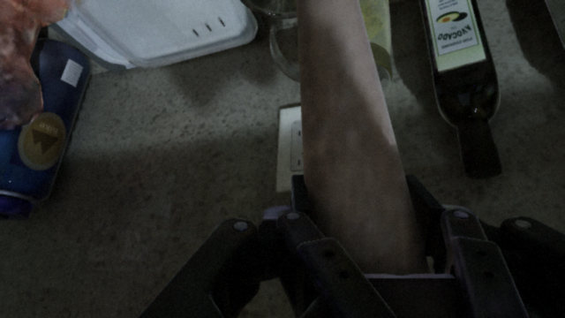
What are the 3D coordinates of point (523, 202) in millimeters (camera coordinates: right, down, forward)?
(225, 41, 320)

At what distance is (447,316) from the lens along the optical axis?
81 millimetres

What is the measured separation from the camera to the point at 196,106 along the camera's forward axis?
1.671ft

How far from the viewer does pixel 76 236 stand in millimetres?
484

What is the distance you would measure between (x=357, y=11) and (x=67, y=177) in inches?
20.54

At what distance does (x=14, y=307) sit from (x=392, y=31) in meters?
0.632

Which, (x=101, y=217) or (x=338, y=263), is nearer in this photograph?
(x=338, y=263)

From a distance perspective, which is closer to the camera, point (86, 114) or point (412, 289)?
point (412, 289)

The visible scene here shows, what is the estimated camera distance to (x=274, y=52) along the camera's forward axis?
1.255ft

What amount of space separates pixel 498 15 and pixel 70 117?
61.6 cm

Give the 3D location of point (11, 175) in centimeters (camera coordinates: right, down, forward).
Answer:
(-36.0, 2.2, 45.3)

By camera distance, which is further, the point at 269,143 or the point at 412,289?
the point at 269,143

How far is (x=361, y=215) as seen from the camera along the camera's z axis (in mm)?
125

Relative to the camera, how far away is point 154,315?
79 millimetres

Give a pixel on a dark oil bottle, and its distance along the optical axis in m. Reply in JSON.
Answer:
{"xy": [447, 26], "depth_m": 0.348}

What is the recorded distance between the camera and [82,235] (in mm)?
480

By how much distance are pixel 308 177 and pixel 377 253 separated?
0.045 metres

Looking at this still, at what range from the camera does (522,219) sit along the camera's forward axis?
118 millimetres
